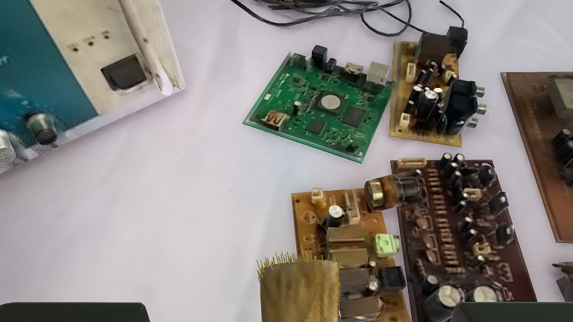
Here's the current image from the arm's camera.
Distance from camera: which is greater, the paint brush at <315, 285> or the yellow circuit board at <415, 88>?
the yellow circuit board

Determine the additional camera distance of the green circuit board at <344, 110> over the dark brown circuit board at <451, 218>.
~55 mm

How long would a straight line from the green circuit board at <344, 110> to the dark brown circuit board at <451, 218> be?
~117 mm

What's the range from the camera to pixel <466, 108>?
~292 mm

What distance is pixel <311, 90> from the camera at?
~338 mm

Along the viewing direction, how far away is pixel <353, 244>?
~245 mm

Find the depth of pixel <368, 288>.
~230 mm

